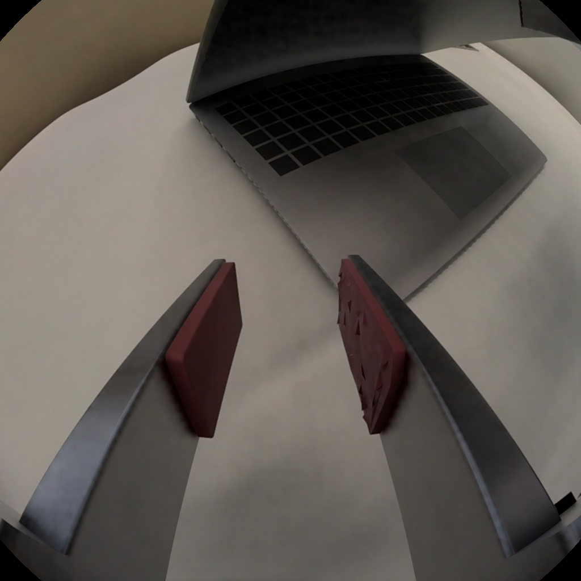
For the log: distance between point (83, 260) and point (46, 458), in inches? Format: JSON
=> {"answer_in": 6.3}
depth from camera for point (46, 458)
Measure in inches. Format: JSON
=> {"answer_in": 4.2}
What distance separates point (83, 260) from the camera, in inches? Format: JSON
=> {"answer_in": 6.2}
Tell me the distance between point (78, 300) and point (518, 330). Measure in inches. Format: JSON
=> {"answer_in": 12.6}
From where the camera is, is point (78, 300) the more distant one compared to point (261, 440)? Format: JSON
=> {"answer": true}
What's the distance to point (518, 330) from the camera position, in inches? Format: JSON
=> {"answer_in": 5.5}
